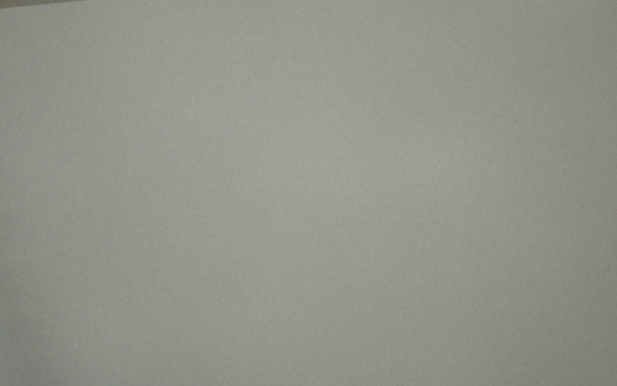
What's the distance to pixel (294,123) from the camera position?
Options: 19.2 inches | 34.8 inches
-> 34.8 inches
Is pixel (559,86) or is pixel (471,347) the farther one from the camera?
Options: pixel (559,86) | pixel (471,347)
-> pixel (471,347)
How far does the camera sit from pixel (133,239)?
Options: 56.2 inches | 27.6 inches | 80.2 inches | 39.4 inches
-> 39.4 inches
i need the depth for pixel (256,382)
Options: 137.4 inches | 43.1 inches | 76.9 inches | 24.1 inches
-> 43.1 inches
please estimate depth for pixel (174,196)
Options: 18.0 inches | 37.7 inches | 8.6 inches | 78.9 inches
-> 37.7 inches
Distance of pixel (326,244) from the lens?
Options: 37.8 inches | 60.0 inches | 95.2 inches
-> 37.8 inches
